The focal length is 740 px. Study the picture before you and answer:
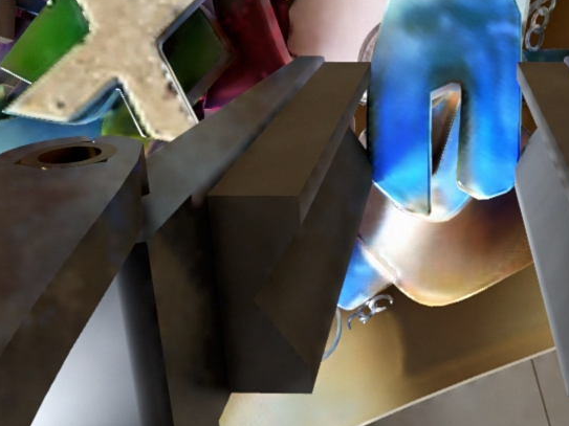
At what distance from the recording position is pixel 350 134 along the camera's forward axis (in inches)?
4.66

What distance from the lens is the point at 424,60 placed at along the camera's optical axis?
0.117 meters

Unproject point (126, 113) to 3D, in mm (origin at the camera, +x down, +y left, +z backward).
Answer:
(-24, 37, -189)

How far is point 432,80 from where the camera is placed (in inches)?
4.60

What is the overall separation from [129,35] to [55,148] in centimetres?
12.5

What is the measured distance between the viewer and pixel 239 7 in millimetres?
188

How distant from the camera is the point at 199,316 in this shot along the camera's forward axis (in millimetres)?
61

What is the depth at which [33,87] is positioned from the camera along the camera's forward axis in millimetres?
176

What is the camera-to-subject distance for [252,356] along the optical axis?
0.222 ft

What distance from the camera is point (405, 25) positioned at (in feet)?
0.387

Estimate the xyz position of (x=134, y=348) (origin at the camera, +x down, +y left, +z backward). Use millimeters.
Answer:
(9, 10, -53)

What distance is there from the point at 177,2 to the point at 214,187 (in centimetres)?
12.0

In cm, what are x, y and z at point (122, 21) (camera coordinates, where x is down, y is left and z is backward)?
(-4.3, 3.5, -17.4)

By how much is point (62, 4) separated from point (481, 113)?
0.111m

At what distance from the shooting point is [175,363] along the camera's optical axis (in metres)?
0.056
